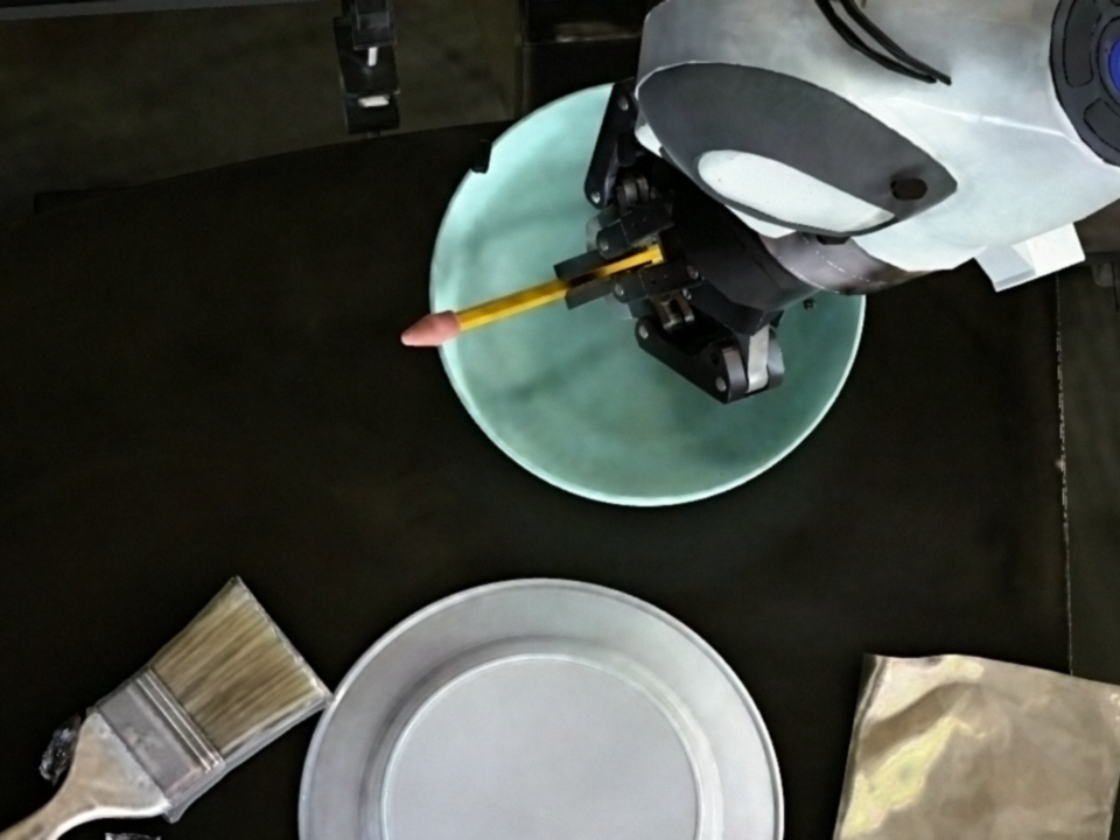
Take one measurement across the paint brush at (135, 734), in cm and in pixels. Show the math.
Real size ≈ 5.4 cm
Opposite edges: (105, 696), (190, 803)
Apparent size = √((190 − 105)² + (803 − 696)²) = 137 px
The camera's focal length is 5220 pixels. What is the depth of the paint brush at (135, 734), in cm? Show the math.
Depth = focal length × real size / apparent size = 5220 × 5.4 / 137 = 205.8 cm
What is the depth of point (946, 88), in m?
1.722
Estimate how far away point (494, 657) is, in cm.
205.3
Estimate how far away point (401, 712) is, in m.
2.049
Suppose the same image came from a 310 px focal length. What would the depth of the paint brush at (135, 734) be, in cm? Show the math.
Depth = focal length × real size / apparent size = 310 × 5.4 / 137 = 12.2 cm
